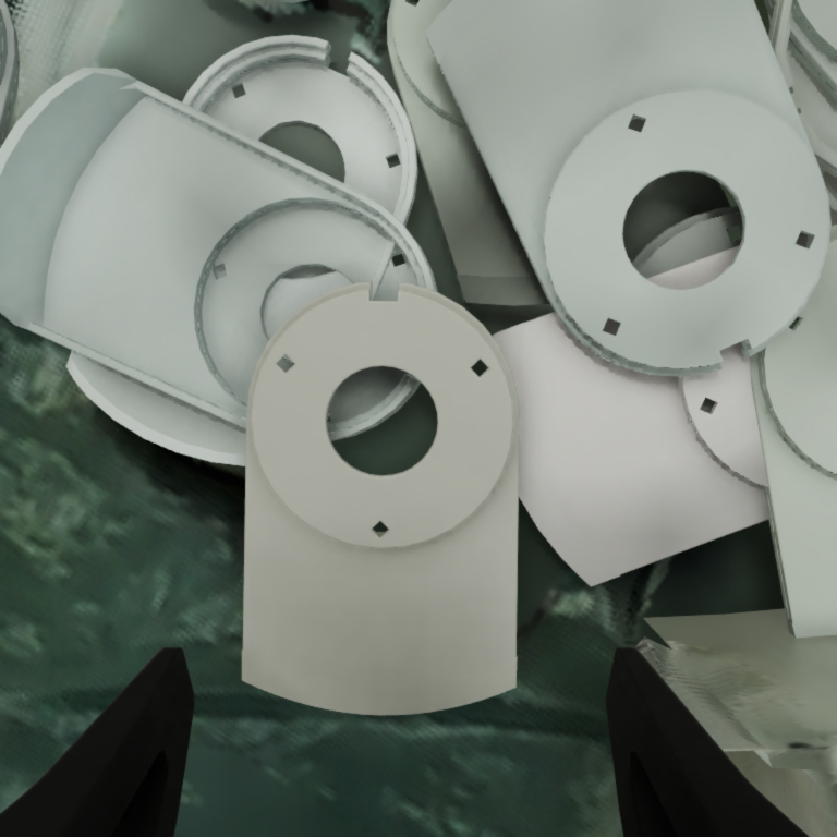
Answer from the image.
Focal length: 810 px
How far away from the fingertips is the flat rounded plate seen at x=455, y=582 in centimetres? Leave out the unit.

3.5

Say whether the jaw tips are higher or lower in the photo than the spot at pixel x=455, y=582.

lower

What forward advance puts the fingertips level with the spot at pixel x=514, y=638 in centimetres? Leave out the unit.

2.6

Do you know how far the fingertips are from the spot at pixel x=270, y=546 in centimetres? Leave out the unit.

4.5

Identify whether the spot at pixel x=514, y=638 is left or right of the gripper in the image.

right

